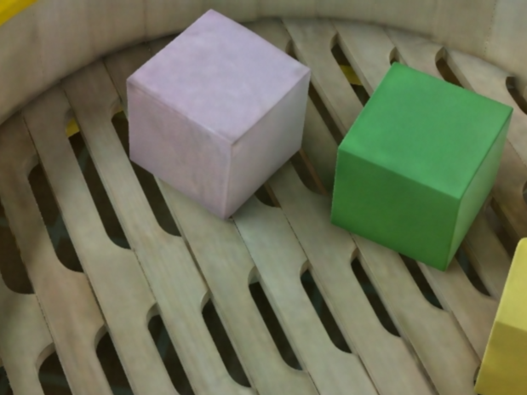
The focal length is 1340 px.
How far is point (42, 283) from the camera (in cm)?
35.0
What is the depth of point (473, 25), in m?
0.39
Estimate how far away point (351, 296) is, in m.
0.35
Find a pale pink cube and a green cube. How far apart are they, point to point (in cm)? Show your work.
Pale pink cube: pixel (186, 100), depth ≈ 34.1 cm
Green cube: pixel (440, 143), depth ≈ 33.6 cm
Difference in the image plane ≈ 6.5 cm
Depth difference = 34.1 - 33.6 = 0.5 cm
Straight-line distance = √(difference in the image plane² + depth difference²) = √(6.5² + 0.5²) = 6.5 cm
